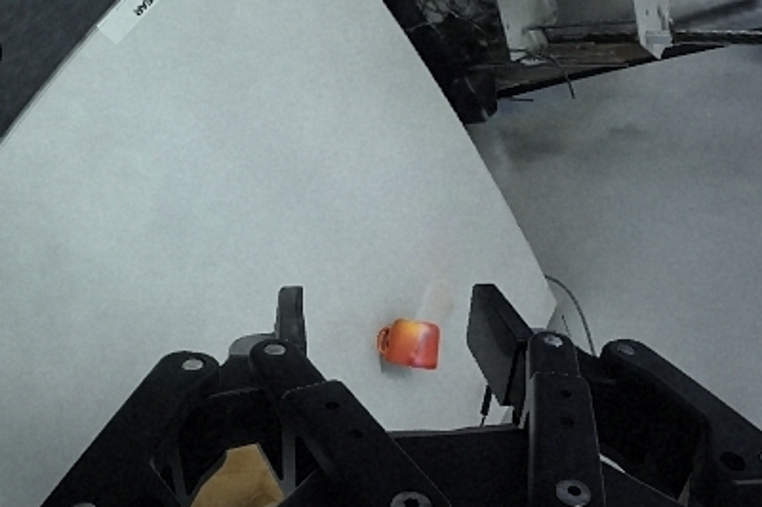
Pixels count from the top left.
the red orange cup sideways correction	Right by 82 mm.
tool-frame move to the point at (x=143, y=336)	Left by 143 mm, then down by 119 mm, then forward by 204 mm.
the point at (x=229, y=243) fingertip range	280 mm.
end effector advance needed to reach the red orange cup	333 mm.
Up or down in image to aim the gripper at the red orange cup	Down.
